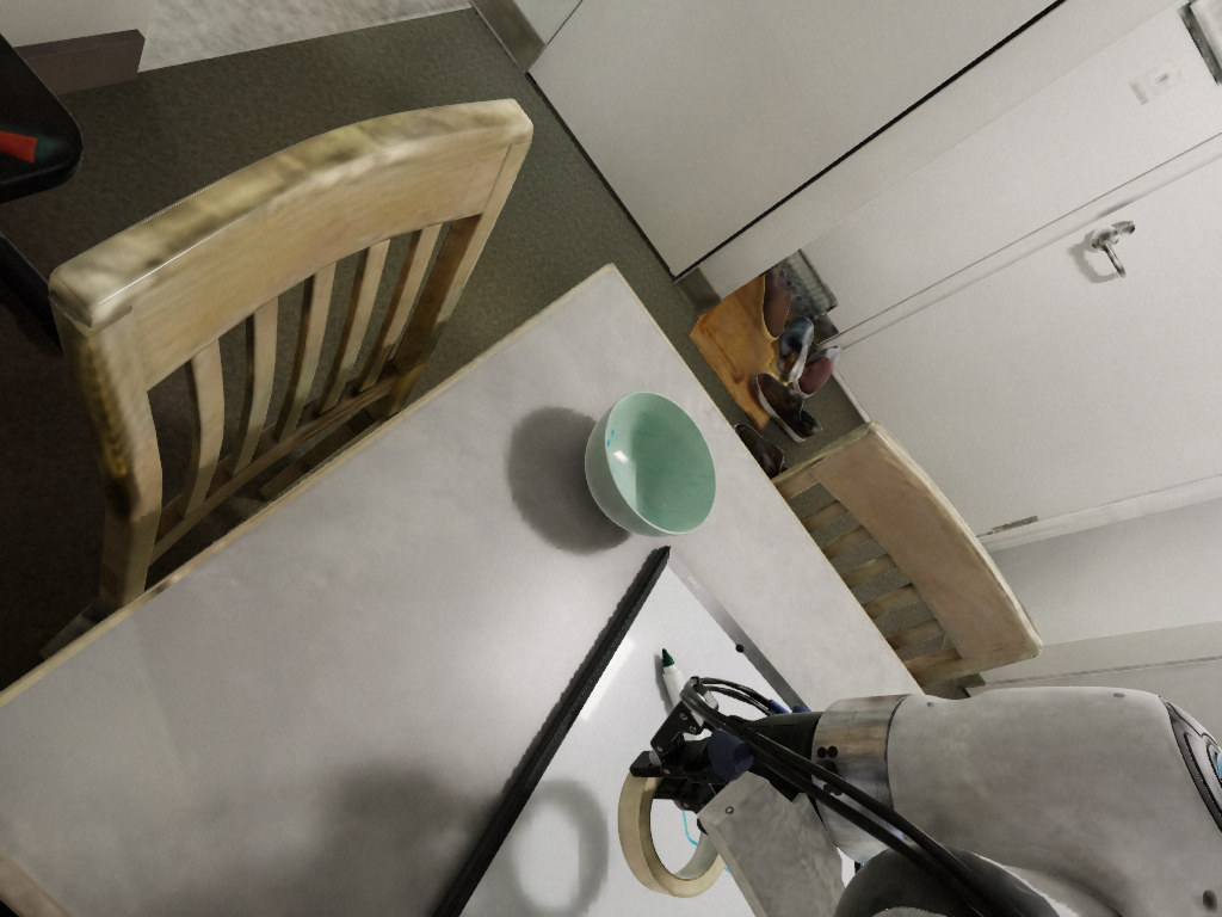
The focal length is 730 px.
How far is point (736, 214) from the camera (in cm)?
206.3
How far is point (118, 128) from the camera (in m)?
1.326
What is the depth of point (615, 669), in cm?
66.7
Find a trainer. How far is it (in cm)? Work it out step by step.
Pixel: (773, 392)
Opposite edges: (756, 374), (813, 434)
Size in pixels = sqrt((813 - 756)**2 + (434 - 374)**2) = 83 px
Real size ~ 27.6 cm
Depth = focal length * real size / size in pixels = 730 * 27.6 / 83 = 242.7 cm
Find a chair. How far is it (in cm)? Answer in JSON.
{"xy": [352, 201], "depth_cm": 54.1}
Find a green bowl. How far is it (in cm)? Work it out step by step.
Pixel: (673, 462)
Opposite edges: (650, 390), (650, 537)
Size in pixels = 537 - 390 = 147 px
Real size ~ 15.1 cm
Depth = focal length * real size / size in pixels = 730 * 15.1 / 147 = 75.0 cm
